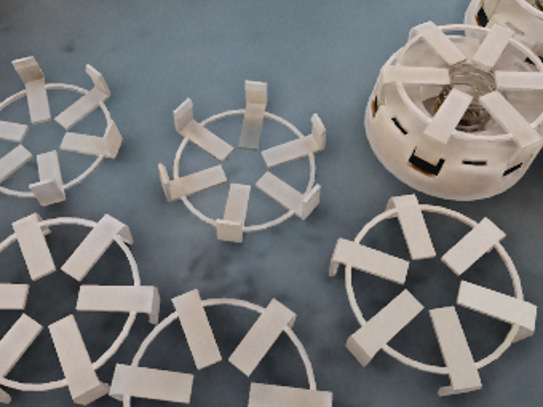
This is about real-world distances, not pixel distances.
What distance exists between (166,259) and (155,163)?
40 millimetres

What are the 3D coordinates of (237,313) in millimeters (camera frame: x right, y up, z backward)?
(-12, -36, -179)

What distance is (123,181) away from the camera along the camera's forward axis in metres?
0.201

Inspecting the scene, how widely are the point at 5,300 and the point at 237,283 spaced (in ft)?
0.241

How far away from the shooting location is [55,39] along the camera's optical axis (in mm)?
234

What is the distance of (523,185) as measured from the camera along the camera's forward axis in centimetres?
20.4

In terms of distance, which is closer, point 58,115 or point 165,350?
point 165,350

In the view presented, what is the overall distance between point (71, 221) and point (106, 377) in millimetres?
52

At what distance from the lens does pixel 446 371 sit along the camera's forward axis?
0.159 meters

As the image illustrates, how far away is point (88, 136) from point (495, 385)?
16.9 cm

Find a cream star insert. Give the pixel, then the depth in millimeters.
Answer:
[142,300], 166 millimeters

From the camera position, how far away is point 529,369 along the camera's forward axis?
0.174m

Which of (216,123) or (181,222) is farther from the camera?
(216,123)

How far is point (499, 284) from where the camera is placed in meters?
0.186

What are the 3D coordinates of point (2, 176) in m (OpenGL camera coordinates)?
(-0.103, 0.010, -0.199)

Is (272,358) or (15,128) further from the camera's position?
(15,128)

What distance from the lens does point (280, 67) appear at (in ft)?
0.752

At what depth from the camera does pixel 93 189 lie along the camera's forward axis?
0.655 feet
